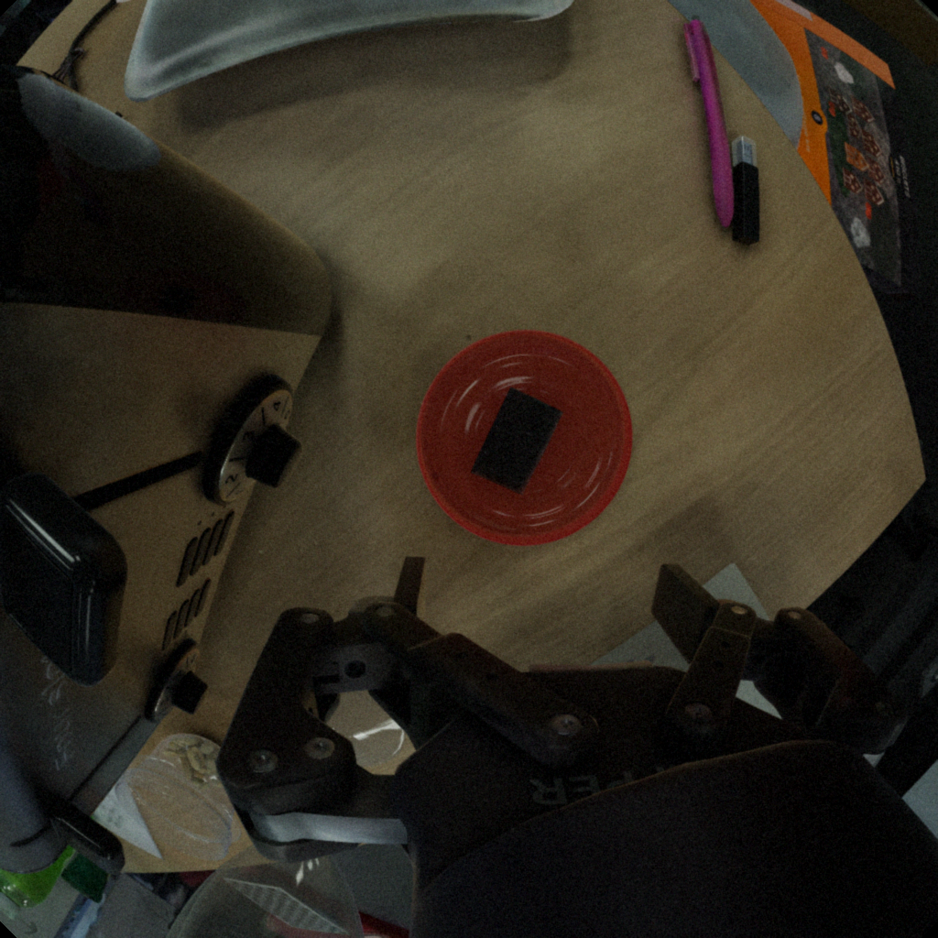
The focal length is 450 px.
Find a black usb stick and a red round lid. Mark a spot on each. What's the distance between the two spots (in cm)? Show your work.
Black usb stick: pixel (749, 215), depth ≈ 16.0 cm
Red round lid: pixel (512, 418), depth ≈ 18.2 cm
Gap across the image ≈ 15.2 cm
Depth gap = 18.2 − 16.0 = 2.2 cm
Distance = √(gap across the image² + depth gap²) = √(15.2² + 2.2²) = 15.4 cm
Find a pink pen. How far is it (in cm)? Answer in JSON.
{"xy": [717, 118], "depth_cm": 14.9}
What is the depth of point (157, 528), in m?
0.11
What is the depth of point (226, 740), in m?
0.06
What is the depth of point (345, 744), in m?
0.06
